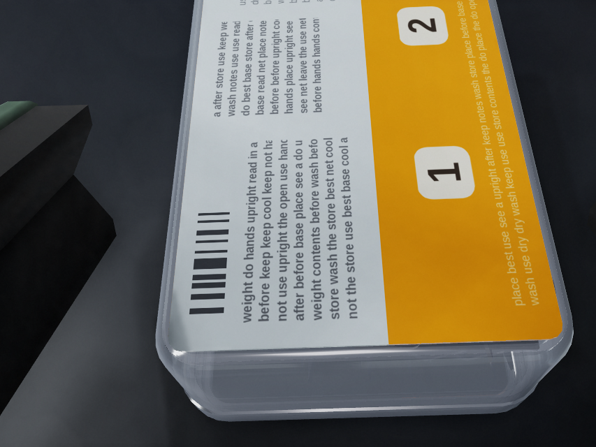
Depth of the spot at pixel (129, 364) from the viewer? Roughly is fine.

About 0.11 m.

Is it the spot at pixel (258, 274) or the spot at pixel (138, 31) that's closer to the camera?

The nearer one is the spot at pixel (258, 274).

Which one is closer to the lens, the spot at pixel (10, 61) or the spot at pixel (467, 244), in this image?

The spot at pixel (467, 244), by the look of it.

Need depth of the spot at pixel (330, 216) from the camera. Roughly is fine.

Around 0.08 m.

